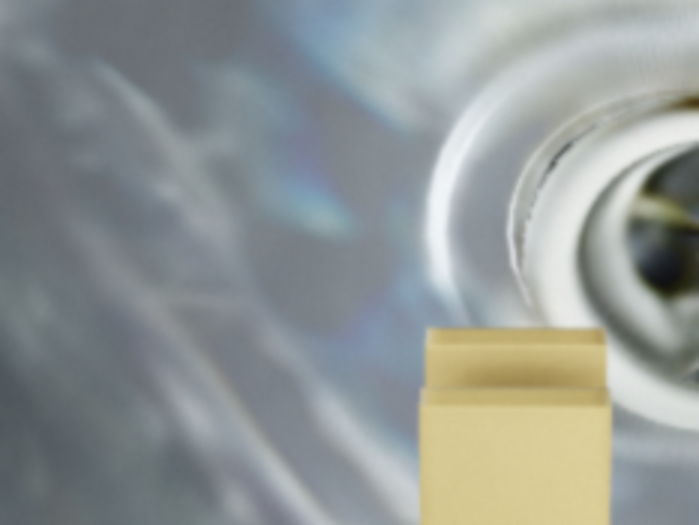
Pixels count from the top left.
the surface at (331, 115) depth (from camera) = 604 mm
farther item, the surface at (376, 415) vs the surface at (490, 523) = the surface at (376, 415)
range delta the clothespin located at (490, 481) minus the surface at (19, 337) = -498 mm
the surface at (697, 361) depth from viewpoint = 637 mm
